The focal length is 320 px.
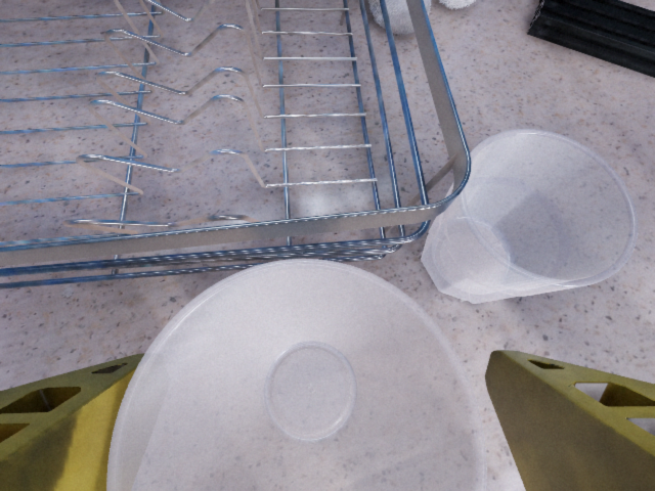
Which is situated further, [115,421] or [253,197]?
[253,197]

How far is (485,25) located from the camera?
326mm

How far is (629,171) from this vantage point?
268mm

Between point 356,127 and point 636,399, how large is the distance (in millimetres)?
253

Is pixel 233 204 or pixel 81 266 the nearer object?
pixel 81 266

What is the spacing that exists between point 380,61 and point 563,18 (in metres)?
0.177

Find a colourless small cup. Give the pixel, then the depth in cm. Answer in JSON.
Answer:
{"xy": [536, 213], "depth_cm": 20.0}

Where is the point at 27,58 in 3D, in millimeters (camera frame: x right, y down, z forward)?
(-276, -172, 293)

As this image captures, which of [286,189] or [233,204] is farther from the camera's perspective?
[233,204]

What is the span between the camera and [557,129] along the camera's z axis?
28.1 centimetres

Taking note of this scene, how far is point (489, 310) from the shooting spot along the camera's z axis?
0.733ft

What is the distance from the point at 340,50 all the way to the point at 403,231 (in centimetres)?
22.1

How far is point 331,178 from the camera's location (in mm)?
257

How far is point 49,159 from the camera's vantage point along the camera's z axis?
257 millimetres

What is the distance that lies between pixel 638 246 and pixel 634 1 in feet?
0.979

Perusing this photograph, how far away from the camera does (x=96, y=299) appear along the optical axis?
219mm

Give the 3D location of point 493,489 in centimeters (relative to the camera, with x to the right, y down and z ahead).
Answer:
(9.7, 14.3, 18.7)

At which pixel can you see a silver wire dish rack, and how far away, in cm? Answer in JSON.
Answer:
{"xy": [422, 30], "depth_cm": 16.4}

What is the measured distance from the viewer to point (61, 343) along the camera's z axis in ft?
0.684
